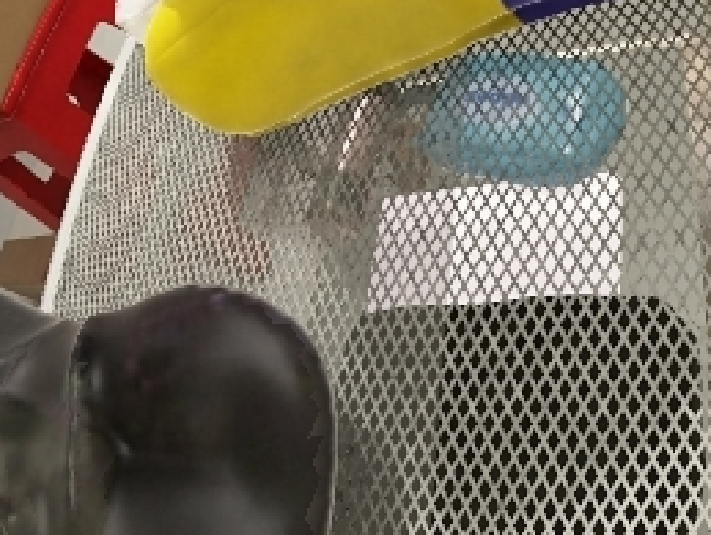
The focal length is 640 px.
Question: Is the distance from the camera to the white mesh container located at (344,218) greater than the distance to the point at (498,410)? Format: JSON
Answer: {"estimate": false}

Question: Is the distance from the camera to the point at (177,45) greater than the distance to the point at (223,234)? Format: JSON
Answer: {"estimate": false}

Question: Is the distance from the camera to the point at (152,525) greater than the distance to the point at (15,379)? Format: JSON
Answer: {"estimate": false}

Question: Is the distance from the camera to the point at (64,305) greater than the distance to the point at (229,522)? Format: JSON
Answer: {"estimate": true}

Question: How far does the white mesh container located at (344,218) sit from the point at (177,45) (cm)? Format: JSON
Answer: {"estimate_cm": 6.8}

